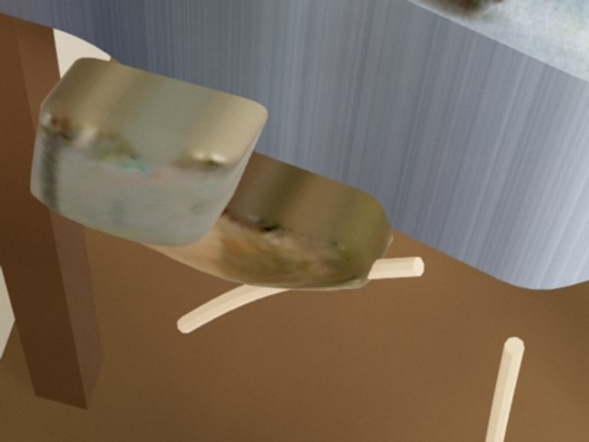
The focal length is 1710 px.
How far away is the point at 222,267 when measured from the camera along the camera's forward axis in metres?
0.450

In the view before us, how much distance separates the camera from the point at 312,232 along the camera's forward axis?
1.370 feet

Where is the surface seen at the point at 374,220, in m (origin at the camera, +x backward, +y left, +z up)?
(-0.421, -0.020, 0.000)

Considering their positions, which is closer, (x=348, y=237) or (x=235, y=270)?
(x=348, y=237)

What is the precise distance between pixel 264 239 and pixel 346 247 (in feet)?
0.072

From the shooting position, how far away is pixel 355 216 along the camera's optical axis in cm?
41.7

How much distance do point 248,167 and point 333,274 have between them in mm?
35

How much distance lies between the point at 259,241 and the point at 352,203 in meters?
0.026

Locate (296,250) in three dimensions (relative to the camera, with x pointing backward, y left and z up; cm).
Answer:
(-42.4, -0.1, -0.7)

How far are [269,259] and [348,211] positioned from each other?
0.091 ft

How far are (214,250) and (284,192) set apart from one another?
1.20 inches

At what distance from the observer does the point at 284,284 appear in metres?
0.445

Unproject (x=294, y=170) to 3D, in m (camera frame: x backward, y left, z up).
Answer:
(-0.423, 0.000, 0.012)

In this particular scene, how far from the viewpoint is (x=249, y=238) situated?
0.429 metres

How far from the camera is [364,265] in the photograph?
1.403ft

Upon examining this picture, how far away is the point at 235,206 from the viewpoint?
1.389 feet

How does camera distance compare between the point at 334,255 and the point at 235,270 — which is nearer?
the point at 334,255

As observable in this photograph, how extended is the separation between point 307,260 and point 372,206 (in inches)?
0.85

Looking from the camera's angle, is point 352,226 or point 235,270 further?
point 235,270

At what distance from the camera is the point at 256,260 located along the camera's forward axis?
436 mm

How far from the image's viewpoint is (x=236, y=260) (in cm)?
44.1
